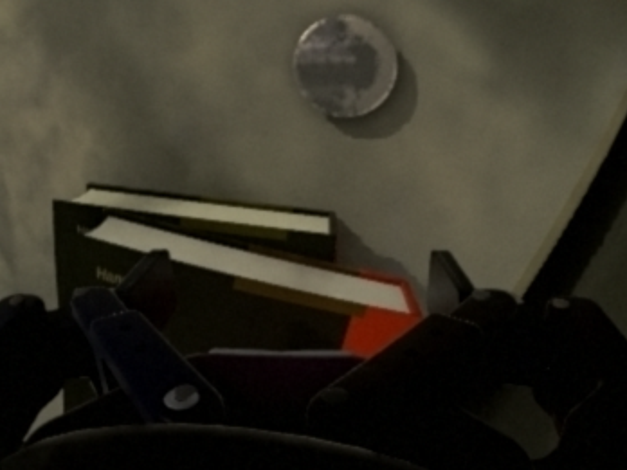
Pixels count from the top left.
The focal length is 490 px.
1. Which is nearer to us in this shot, the silver disc @ [336, 83] or point [56, 352]?
point [56, 352]
2. Which is nearer to us in this shot, the black book @ [299, 236] or point [11, 451]?
point [11, 451]
3. Which is nearer to us in this shot, point [327, 171] or point [600, 281]?
point [327, 171]
4. Which is nearer to us in this shot, point [586, 53] or point [17, 406]?
point [17, 406]
